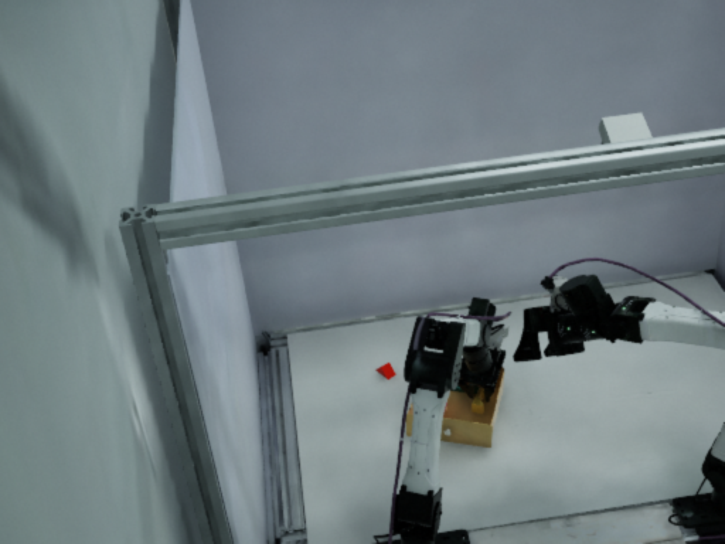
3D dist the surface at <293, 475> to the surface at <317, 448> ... 0.3 feet.
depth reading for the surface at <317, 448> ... 7.3 feet.
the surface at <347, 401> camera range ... 7.6 feet.
